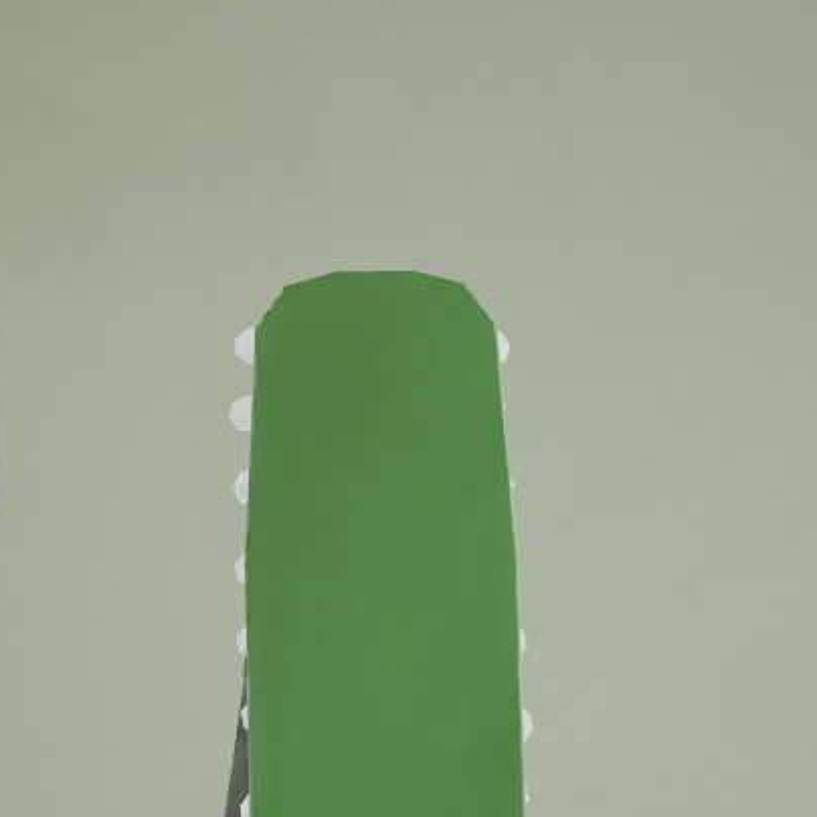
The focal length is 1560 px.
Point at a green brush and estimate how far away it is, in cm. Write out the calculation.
Pixel: (342, 563)
Edges: (246, 687), (521, 682)
Span in the image = sqrt((521 - 246)^2 + (687 - 682)^2) = 275 px
Physical span ≈ 2.5 cm
Depth = focal length * physical span / span in the image = 1560 * 2.5 / 275 = 14.2 cm
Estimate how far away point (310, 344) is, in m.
0.154
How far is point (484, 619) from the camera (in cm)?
14.6
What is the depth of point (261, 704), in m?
0.144
